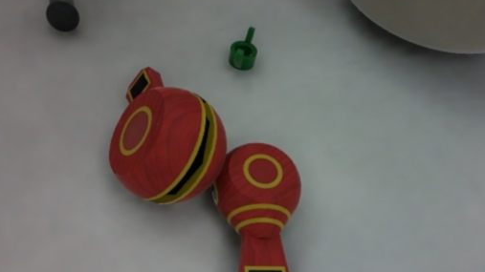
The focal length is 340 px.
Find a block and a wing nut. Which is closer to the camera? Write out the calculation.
Block: at (186, 135), depth ~ 12.5 cm
Wing nut: at (239, 55), depth ~ 20.7 cm
Compare the depths: 12.5 < 20.7
Answer: block
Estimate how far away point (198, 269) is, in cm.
14.3
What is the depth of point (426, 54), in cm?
27.7
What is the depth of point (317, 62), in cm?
24.6
